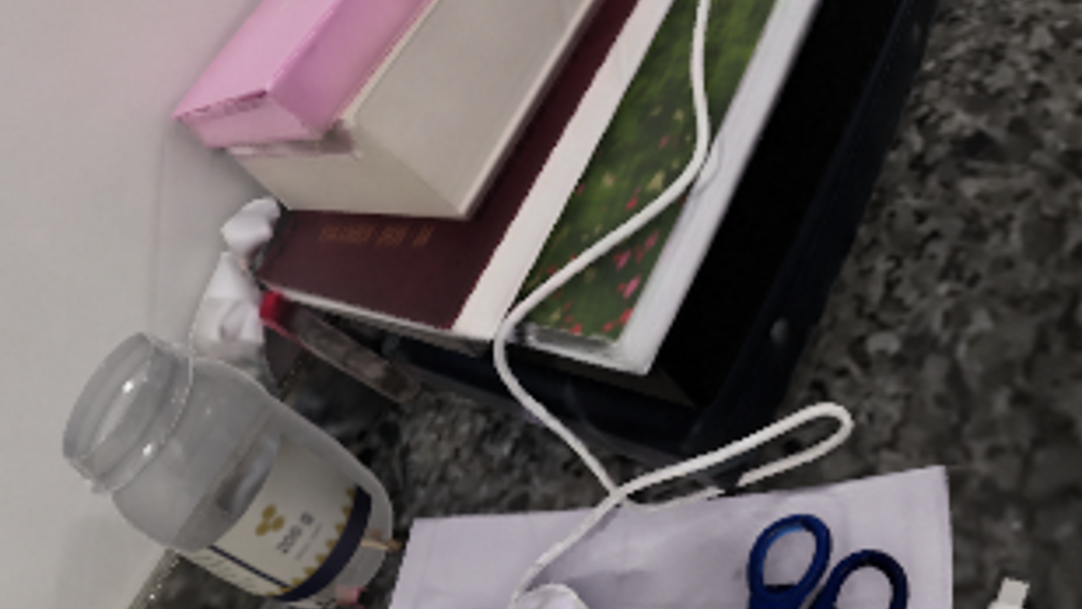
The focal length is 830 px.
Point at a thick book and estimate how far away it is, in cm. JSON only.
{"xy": [439, 138], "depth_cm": 25.9}
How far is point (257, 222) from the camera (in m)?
0.360
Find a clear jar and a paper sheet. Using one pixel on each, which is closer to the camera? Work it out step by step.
Clear jar: pixel (183, 435), depth ≈ 29.0 cm
Paper sheet: pixel (677, 600), depth ≈ 24.8 cm
Compare the depths: 24.8 < 29.0
Closer: paper sheet
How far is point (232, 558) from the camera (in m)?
0.309
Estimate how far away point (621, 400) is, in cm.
28.3
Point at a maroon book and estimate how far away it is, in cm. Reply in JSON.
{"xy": [411, 274], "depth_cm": 28.1}
